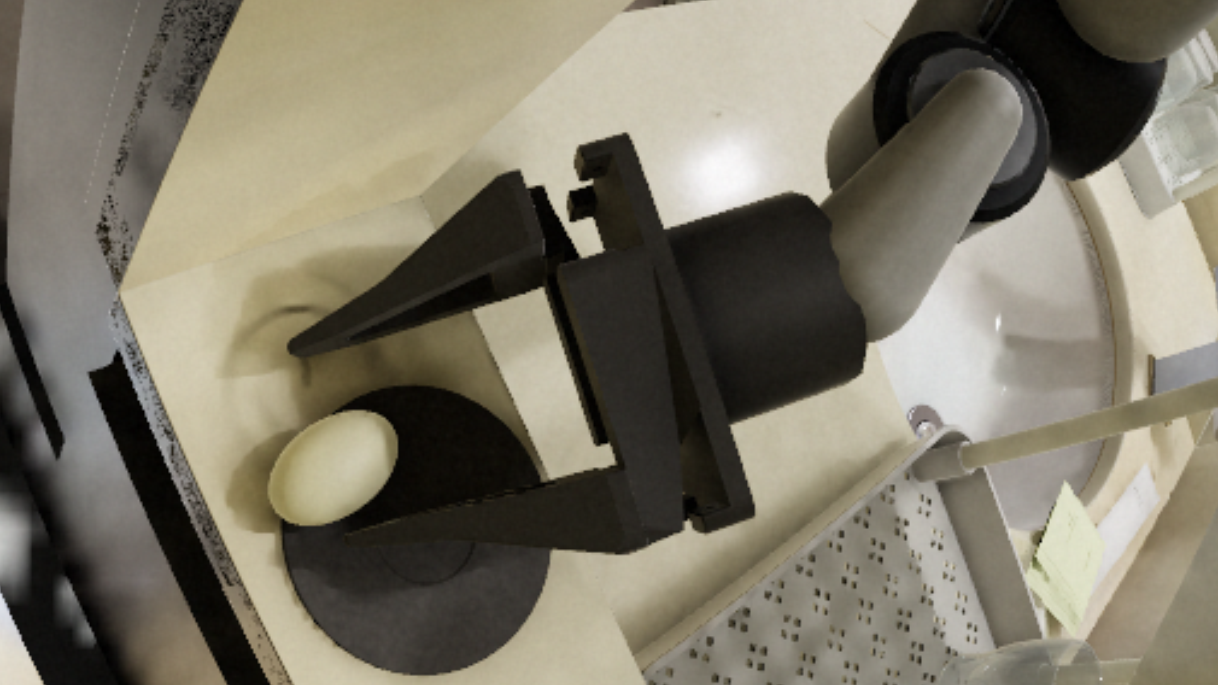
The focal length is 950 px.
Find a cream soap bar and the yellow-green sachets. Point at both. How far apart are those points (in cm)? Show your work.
Cream soap bar: at (341, 486), depth ~ 25.0 cm
Yellow-green sachets: at (1067, 555), depth ~ 56.9 cm
Gap across the image ~ 45.5 cm
Depth gap = 56.9 - 25.0 = 31.9 cm
Straight-line distance = sqrt(gap across the image**2 + depth gap**2) = sqrt(45.5**2 + 31.9**2) = 55.6 cm
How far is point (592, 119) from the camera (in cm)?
48.2
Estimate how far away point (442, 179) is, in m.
0.426
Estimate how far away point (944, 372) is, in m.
0.822
